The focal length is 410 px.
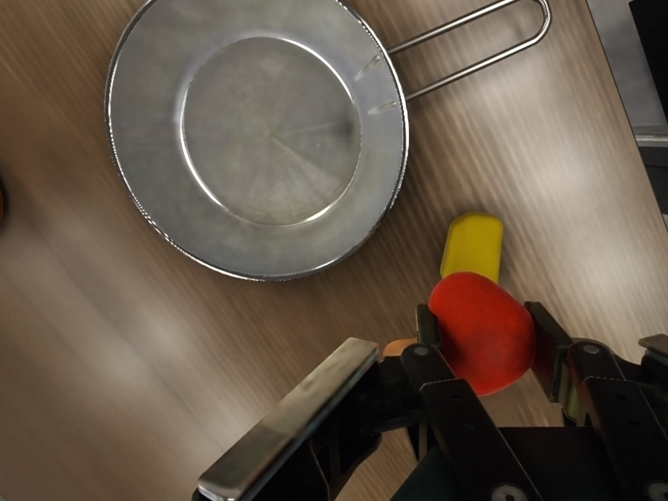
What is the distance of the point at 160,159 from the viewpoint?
21.9 centimetres

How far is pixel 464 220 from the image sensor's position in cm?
19.9

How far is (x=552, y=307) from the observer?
0.22 meters

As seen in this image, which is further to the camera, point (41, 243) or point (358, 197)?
point (41, 243)

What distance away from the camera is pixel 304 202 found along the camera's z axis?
0.22 m

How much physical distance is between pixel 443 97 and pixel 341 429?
0.16m

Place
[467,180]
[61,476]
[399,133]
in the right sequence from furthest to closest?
1. [61,476]
2. [467,180]
3. [399,133]

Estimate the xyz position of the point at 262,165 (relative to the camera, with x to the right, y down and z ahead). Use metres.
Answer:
(-0.035, -0.044, 0.221)

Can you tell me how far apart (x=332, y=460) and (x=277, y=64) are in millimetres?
178

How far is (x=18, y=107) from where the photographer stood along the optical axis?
235 mm

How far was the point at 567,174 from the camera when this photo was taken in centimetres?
19.8

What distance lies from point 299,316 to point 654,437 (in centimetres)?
18.9

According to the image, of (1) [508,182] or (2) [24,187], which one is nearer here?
(1) [508,182]

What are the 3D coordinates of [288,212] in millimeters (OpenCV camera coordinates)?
(-23, -20, 226)

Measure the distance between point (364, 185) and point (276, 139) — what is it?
51mm

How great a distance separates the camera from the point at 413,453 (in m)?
0.11

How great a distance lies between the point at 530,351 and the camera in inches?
5.32

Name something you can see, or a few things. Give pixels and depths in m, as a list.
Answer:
- silver pan (278,131): 0.215 m
